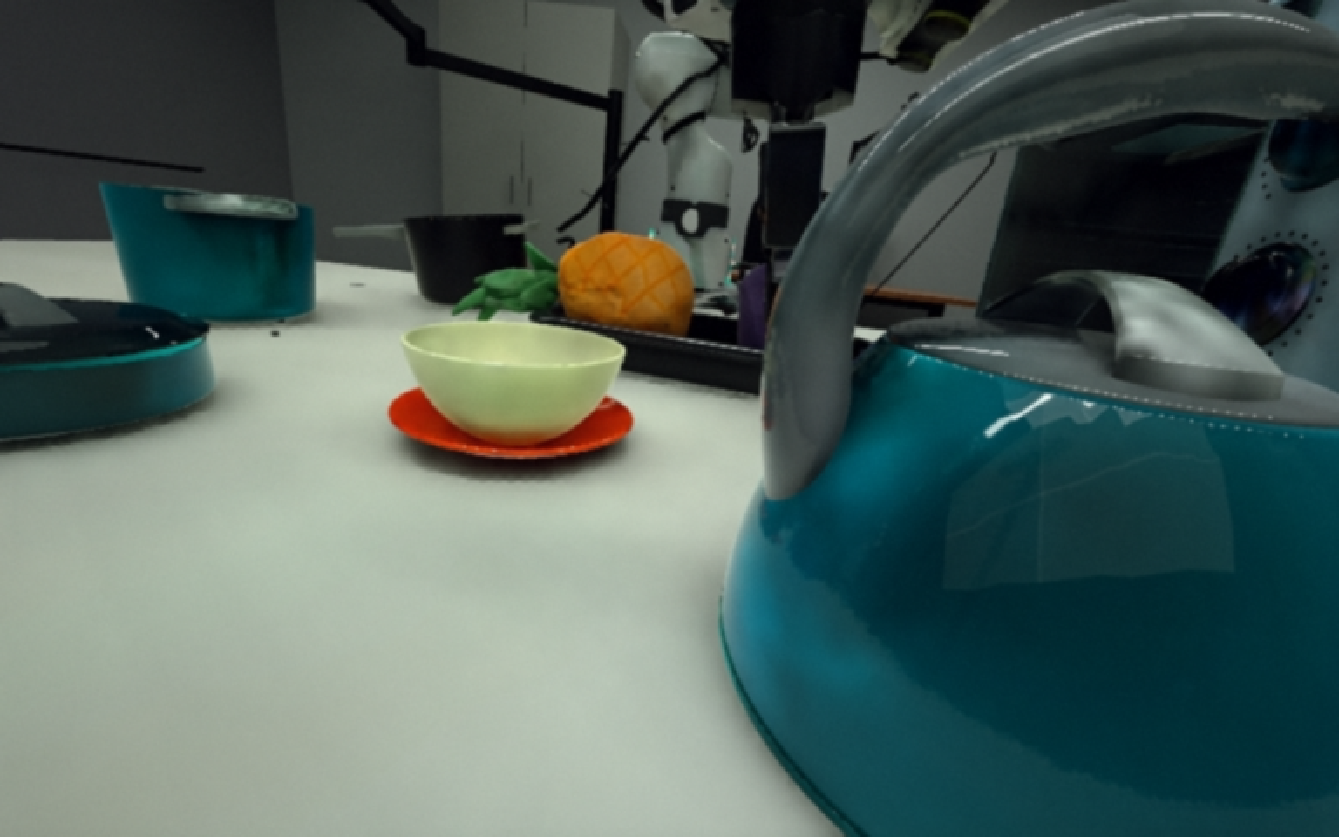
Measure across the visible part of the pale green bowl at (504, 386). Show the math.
Actual span ≈ 6.6 cm
Opposite edges: (414, 377), (608, 389)
Span in the image = √((608 - 414)² + (389 - 377)²) = 194 px
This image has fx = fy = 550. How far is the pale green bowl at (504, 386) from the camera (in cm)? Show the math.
Distance from the camera = focal length · actual span / span in the image = 550 · 6.6 / 194 = 18.7 cm
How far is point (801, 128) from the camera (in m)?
0.27
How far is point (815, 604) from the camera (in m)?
0.09
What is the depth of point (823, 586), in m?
0.09
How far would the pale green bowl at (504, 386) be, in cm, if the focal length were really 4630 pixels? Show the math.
Distance from the camera = focal length · actual span / span in the image = 4630 · 6.6 / 194 = 157.5 cm
